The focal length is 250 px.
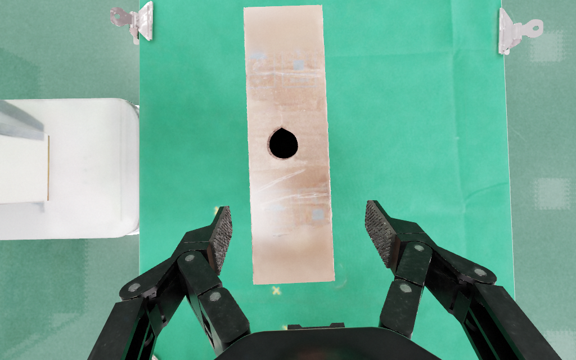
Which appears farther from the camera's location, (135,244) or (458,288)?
(135,244)

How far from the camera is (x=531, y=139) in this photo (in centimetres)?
115.6

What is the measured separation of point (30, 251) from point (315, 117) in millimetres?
1556

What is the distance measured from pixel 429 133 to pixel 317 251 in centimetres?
34.8

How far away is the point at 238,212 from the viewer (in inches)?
15.77

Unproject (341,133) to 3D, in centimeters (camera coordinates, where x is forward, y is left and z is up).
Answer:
(40.6, -8.6, 7.5)

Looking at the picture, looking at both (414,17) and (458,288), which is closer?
(458,288)

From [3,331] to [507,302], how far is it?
179.4 centimetres

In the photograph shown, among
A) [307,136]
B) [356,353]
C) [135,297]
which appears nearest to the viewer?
[356,353]

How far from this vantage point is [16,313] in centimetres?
111.1

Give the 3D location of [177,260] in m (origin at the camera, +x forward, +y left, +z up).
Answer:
(0.107, 0.047, -0.034)

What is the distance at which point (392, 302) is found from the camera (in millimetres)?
84

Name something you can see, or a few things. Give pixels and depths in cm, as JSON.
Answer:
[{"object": "bulldog clip", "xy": [505, 25], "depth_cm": 41.1}, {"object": "brown cardboard box", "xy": [275, 134], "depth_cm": 20.1}]

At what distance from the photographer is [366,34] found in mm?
412

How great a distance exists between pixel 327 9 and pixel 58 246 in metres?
1.427

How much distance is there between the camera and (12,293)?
111.3cm

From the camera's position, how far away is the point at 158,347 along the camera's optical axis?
15.47 inches

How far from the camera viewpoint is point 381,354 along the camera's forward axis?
67 millimetres
